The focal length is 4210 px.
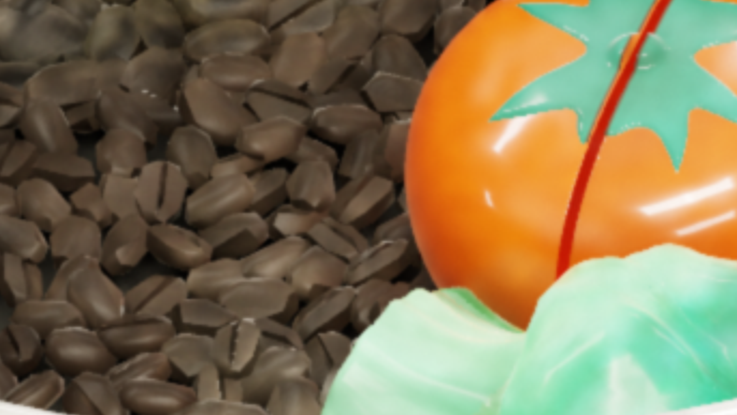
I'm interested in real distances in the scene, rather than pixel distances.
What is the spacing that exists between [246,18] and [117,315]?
0.194ft

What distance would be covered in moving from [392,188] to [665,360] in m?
0.098

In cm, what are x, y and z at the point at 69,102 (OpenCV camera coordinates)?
(-4.1, -1.4, 57.7)

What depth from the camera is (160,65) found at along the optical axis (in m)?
0.581

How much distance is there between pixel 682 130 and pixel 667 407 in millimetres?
49

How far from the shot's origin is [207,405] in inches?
20.99

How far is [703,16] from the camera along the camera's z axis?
519 millimetres

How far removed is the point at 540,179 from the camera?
506 millimetres

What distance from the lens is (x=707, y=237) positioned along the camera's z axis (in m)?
0.502

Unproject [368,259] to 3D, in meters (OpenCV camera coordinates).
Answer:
(0.000, 0.007, 0.551)

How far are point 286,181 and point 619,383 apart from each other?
0.104 metres

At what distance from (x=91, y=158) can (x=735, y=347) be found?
0.415 ft

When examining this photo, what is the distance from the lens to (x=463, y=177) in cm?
51.2

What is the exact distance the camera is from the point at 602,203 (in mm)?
503

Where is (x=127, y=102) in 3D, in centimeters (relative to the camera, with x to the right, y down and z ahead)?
(-3.3, -1.4, 57.6)

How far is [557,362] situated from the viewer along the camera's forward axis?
0.471 metres

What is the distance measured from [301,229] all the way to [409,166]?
0.036 meters

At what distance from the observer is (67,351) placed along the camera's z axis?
54.3 cm
